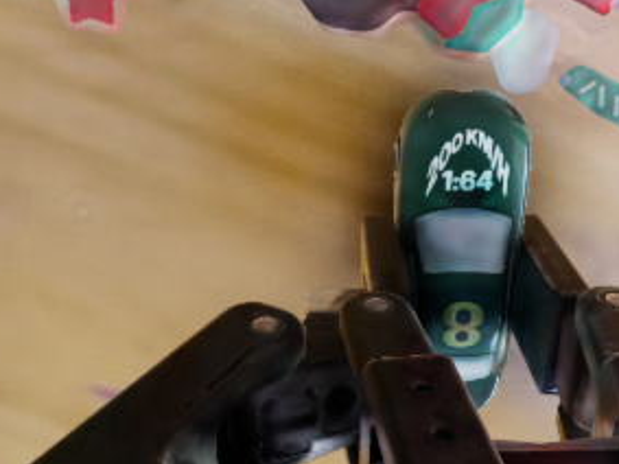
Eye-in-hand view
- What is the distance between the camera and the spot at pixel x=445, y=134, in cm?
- 14.4cm from the camera.
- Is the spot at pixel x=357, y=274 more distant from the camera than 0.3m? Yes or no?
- no
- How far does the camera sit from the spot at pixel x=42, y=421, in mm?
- Roughly 195mm from the viewpoint.
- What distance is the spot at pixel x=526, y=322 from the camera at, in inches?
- That's 5.9in.
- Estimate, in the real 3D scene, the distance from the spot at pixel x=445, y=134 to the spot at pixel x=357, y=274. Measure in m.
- I get 0.046m.
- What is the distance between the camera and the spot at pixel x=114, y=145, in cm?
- It's about 16.5cm away.
